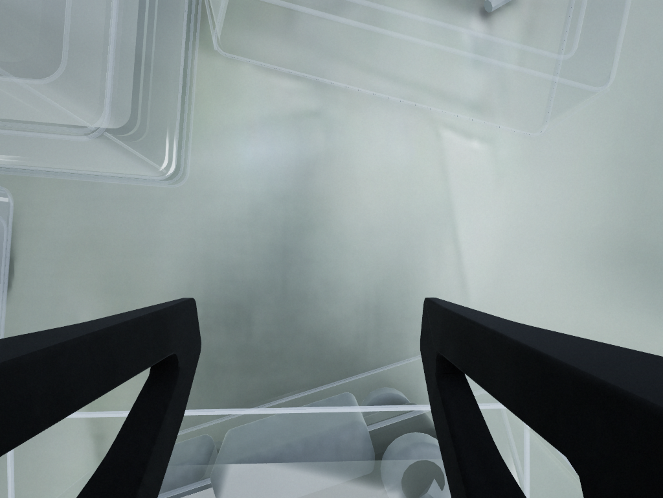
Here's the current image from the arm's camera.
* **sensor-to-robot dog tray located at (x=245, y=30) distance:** 17.2 cm.
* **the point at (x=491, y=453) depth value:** 7.6 cm.
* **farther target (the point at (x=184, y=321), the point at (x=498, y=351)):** The point at (x=184, y=321).
